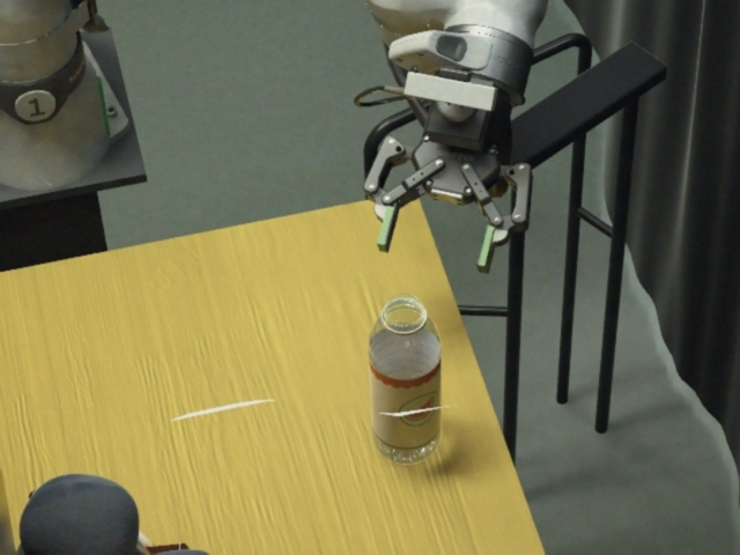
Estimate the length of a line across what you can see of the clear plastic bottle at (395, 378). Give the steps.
Physical span ~ 6.4 cm
Edge pixels: (370, 378), (440, 378)
Span in the image = 440 - 370 = 70 px
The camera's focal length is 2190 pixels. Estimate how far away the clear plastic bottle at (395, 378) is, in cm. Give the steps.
Depth = focal length * physical span / span in the image = 2190 * 6.4 / 70 = 200.2 cm
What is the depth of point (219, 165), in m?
3.366
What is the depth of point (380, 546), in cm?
200.4
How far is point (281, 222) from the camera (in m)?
2.267
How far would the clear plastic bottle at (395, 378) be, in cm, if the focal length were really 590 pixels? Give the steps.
Depth = focal length * physical span / span in the image = 590 * 6.4 / 70 = 53.9 cm
